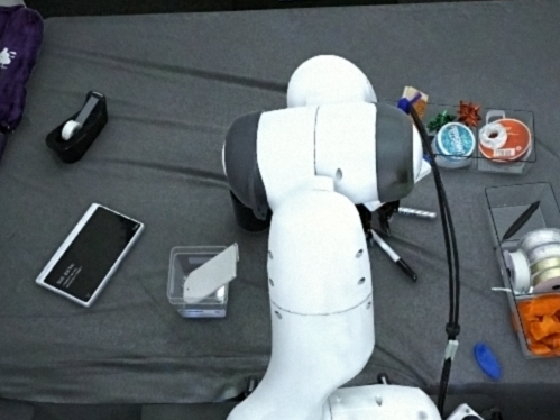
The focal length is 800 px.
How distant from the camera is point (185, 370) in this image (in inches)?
54.05

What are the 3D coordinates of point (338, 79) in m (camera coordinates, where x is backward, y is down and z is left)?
(-0.904, -0.149, -0.066)

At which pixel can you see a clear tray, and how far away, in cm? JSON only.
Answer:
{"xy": [505, 197], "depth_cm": 152.7}

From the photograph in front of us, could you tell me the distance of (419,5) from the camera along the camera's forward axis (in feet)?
6.07

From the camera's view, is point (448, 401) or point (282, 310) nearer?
point (282, 310)

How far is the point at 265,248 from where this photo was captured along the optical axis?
4.985 feet

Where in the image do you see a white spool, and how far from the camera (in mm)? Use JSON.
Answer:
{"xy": [524, 243], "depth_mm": 1439}

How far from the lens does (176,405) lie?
4.472 ft

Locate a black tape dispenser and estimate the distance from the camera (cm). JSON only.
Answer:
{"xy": [94, 125], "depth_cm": 164.5}

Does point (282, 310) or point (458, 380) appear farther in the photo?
point (458, 380)

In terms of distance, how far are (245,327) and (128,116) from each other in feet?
1.82

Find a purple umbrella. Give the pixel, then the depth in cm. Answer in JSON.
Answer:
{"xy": [19, 35], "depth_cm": 173.8}

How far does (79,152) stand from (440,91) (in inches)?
30.37

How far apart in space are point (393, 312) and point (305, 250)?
0.69 metres

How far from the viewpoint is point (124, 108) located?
171.7 cm

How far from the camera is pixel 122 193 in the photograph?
1.60 meters

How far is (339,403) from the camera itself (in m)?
0.90

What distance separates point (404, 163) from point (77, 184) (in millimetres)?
955

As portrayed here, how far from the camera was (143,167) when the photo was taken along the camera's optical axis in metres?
1.63

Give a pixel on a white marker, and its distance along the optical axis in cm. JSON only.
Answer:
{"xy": [413, 279], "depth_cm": 145.8}

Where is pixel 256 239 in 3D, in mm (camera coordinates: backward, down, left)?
(-1531, 57, 45)

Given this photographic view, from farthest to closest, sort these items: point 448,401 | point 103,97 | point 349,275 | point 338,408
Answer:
point 103,97 > point 448,401 > point 338,408 > point 349,275
